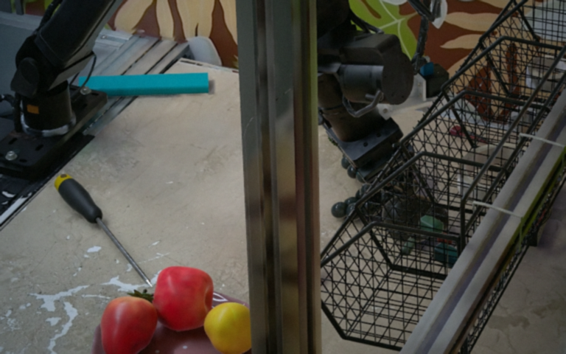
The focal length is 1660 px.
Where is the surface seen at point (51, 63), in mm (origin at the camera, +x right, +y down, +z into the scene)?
(-287, -142, 2066)

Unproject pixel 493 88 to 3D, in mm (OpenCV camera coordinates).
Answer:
(283, -119, 2237)

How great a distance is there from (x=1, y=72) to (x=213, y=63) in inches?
12.02

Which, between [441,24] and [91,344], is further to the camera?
[441,24]

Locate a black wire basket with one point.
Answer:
(521, 113)

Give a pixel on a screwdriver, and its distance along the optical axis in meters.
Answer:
(85, 206), 2.026 meters

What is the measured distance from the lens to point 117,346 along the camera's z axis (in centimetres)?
177.1

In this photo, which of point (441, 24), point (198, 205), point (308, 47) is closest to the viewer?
point (308, 47)

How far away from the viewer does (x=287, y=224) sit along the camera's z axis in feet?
2.773

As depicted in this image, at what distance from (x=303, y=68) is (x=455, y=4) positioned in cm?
140.0

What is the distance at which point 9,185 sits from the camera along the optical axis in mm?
2108

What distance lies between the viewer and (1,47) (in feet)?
7.912

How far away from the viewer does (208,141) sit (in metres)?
2.186

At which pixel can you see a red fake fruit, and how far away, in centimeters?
(187, 293), 179.1 centimeters

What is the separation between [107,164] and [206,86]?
21.3 cm

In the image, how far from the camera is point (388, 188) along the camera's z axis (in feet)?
6.203

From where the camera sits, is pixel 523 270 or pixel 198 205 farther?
pixel 198 205

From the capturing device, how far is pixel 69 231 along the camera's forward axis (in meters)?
2.019

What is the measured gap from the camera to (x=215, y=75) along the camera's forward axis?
2333mm

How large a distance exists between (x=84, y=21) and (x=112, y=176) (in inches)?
8.73
